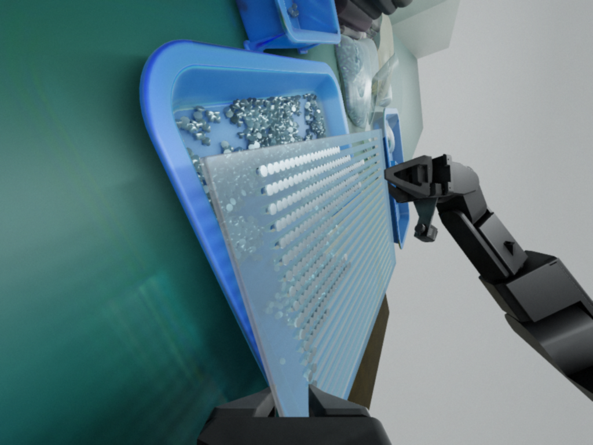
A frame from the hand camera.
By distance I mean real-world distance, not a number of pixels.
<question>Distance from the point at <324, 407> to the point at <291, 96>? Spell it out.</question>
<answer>two hundred eighty-eight millimetres</answer>
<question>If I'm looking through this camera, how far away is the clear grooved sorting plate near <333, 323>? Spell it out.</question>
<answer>two hundred four millimetres</answer>
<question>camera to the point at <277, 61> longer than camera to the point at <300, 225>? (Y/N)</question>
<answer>Y</answer>
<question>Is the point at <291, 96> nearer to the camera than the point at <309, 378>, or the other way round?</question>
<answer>the point at <309, 378></answer>
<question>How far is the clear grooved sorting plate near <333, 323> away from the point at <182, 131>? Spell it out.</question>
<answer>one hundred eighty-five millimetres</answer>
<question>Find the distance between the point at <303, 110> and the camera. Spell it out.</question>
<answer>three hundred ten millimetres</answer>
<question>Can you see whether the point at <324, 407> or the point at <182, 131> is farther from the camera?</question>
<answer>the point at <182, 131></answer>
